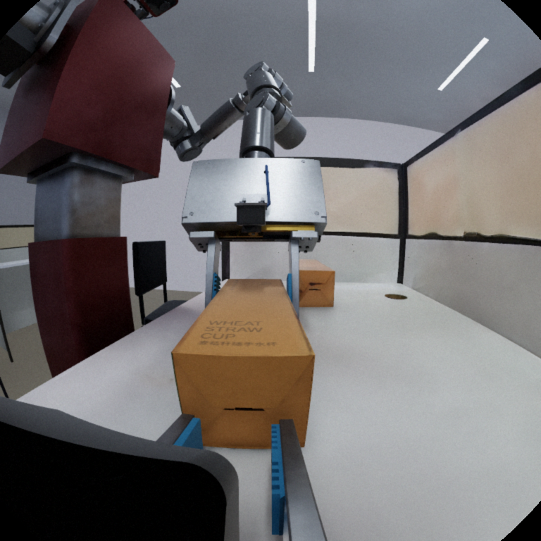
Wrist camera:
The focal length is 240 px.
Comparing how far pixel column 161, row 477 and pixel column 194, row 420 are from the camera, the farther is pixel column 194, row 420.
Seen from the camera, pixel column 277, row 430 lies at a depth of 8 centimeters.
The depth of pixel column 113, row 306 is 33 centimeters.
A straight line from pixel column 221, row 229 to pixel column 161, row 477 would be 24 centimeters long.
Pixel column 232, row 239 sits 25 centimeters from the camera.
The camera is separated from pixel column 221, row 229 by 24 centimeters.
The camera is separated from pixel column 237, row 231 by 24 centimeters.
